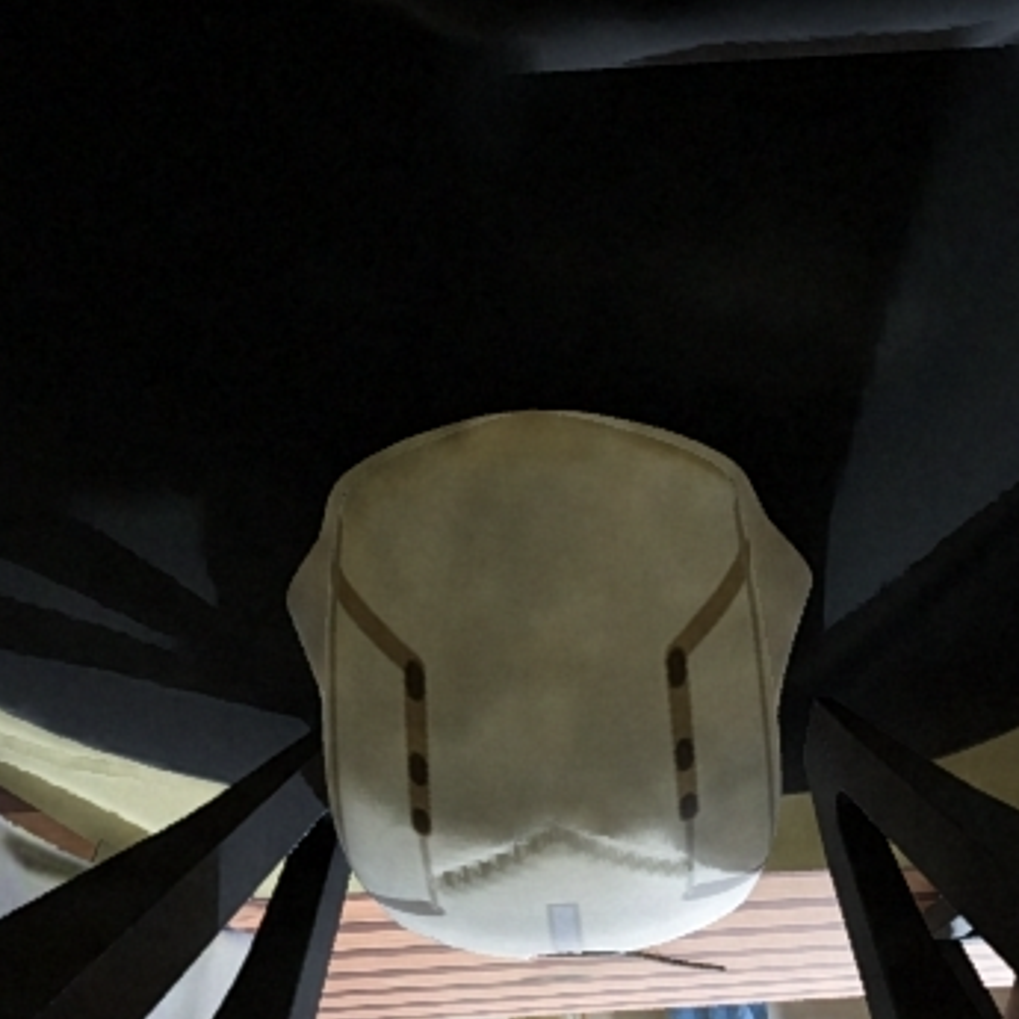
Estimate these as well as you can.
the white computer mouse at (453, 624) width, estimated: 5 cm
